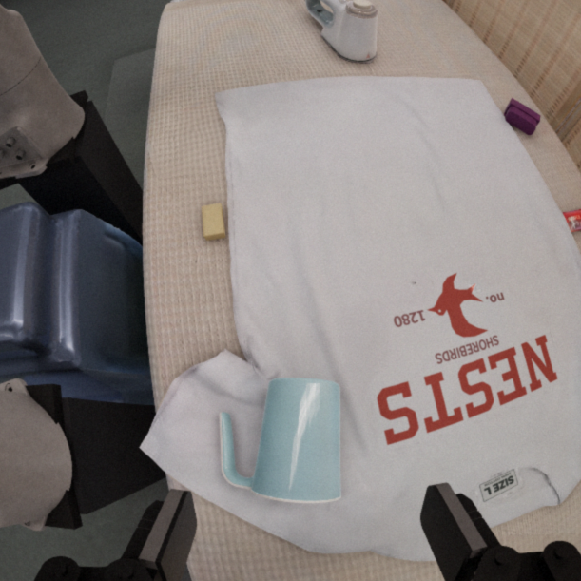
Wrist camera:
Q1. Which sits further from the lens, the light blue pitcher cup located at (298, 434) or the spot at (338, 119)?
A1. The spot at (338, 119)

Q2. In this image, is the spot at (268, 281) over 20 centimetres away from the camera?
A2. Yes

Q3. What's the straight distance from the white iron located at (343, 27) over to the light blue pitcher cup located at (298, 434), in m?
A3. Approx. 0.594 metres

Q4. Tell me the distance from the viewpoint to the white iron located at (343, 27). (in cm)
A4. Approx. 47.0 centimetres

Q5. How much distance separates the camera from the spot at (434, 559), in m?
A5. Approx. 0.284 metres

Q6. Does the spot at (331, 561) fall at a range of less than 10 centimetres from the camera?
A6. No

